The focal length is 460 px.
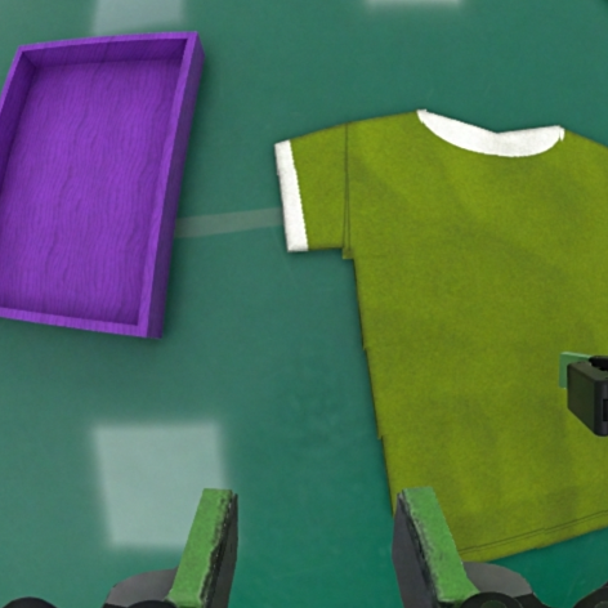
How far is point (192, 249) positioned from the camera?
385mm

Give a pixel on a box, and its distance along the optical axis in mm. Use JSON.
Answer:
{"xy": [77, 218], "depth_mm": 383}

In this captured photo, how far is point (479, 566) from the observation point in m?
0.077

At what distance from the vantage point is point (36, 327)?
37.8 centimetres

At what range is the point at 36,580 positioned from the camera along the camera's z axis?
0.353 metres

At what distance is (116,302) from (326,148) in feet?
0.741

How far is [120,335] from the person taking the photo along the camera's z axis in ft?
1.239

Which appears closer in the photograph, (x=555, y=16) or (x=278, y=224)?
(x=278, y=224)

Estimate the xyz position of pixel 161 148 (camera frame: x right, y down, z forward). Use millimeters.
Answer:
(-129, -139, 390)

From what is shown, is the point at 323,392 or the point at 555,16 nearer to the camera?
the point at 323,392

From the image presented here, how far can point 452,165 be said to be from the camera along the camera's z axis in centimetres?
38.7

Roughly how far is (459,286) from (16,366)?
1.332ft

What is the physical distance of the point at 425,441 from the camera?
364 millimetres

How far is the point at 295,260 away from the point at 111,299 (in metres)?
0.162

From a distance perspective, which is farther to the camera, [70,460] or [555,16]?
[555,16]

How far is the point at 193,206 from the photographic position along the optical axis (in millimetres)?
389

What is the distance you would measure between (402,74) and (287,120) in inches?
4.87

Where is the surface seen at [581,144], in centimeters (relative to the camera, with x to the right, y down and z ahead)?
(28.2, -15.5, 39.1)
